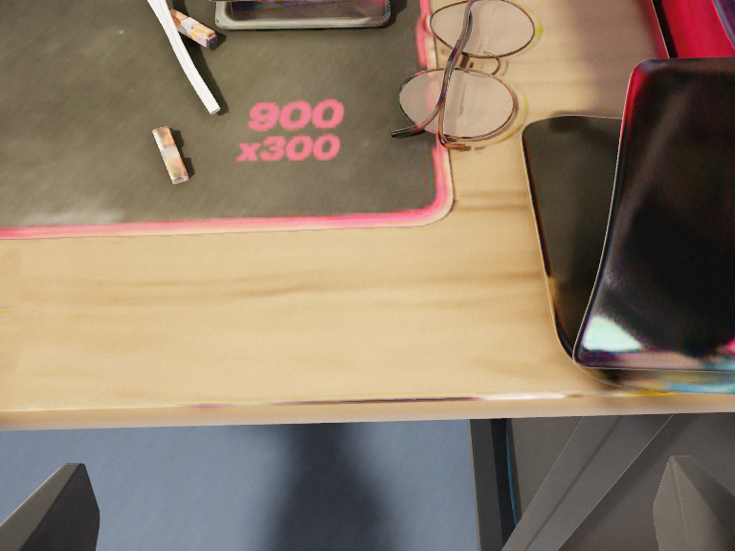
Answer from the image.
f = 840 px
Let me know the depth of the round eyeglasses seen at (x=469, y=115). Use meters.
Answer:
0.473 meters.
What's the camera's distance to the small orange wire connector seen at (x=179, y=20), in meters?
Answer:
0.501 meters.
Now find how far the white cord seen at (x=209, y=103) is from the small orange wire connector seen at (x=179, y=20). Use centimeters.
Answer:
6.9 centimeters.
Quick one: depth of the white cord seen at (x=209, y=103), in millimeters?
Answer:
468 millimeters.
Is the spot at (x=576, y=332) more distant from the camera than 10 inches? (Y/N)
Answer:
Y.
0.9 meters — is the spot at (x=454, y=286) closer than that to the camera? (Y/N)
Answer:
Y.
